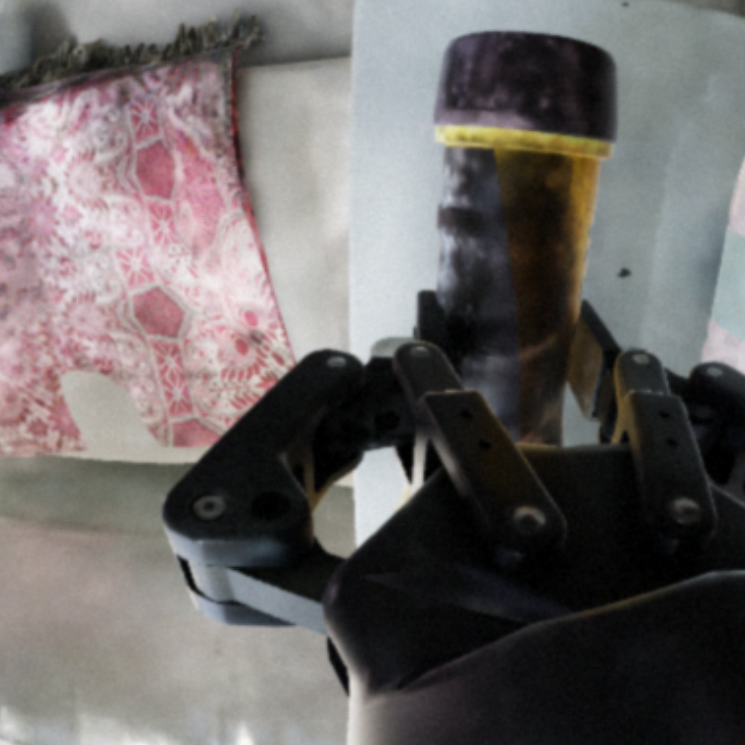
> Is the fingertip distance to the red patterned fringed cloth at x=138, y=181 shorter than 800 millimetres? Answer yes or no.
yes
